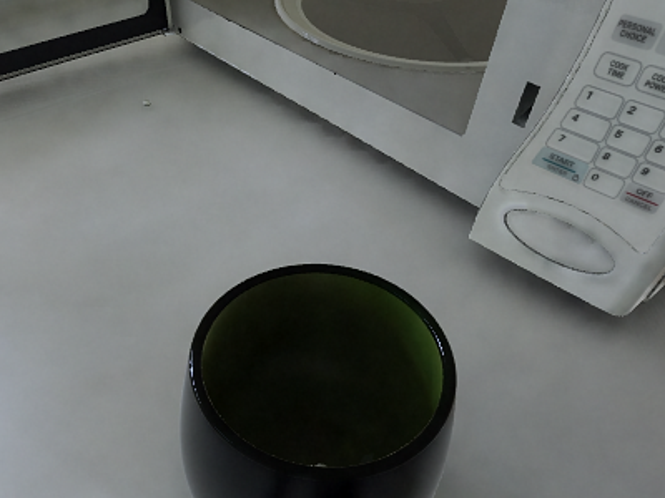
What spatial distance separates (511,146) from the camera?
37.1cm

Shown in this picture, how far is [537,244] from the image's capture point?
0.344m

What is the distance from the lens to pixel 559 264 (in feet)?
1.124

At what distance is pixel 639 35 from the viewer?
27.0 centimetres

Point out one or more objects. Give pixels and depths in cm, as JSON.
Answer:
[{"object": "microwave turntable", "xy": [449, 32], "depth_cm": 53.4}, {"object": "black mug", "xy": [253, 415], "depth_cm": 25.2}]

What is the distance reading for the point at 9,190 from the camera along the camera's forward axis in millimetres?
402

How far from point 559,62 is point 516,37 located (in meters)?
0.029

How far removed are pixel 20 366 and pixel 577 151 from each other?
32.3 cm

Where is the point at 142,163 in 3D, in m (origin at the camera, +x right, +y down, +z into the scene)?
(-0.161, -0.068, 0.444)

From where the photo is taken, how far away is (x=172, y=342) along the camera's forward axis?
0.307 meters

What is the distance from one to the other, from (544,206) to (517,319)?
0.229ft

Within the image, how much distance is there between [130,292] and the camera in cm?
33.3

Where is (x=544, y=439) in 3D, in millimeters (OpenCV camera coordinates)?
(108, 102, 287)

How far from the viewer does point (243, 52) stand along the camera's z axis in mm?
530
